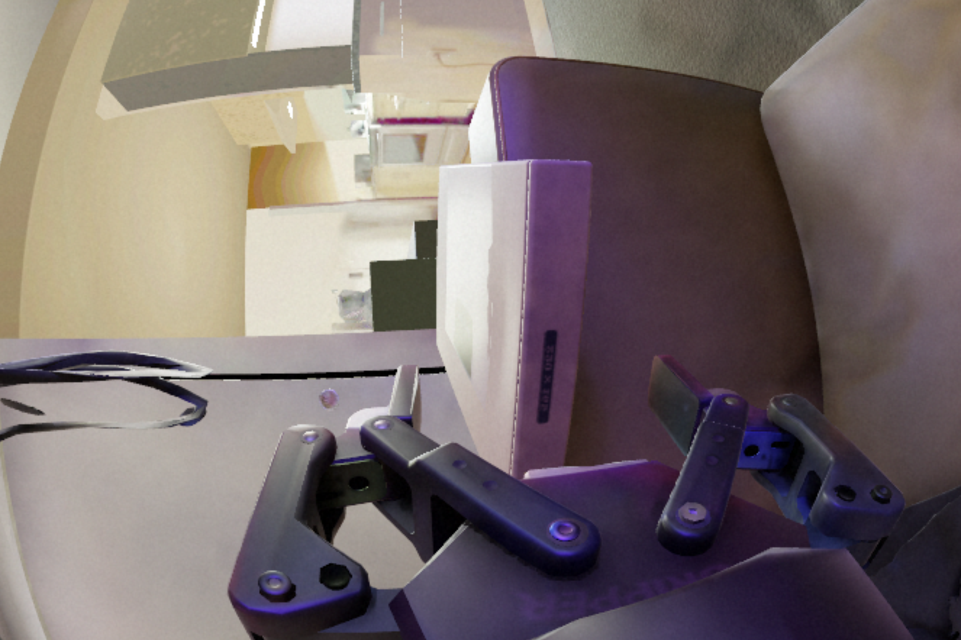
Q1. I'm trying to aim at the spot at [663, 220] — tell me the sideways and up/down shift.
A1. 4.7 inches right, 1.7 inches up

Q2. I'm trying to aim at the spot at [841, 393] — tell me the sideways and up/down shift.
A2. 10.9 inches right, 3.0 inches down

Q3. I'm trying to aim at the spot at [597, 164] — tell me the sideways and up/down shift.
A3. 2.8 inches right, 3.2 inches up

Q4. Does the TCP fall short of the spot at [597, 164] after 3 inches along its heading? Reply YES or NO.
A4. YES

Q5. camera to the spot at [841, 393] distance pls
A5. 10.1 inches

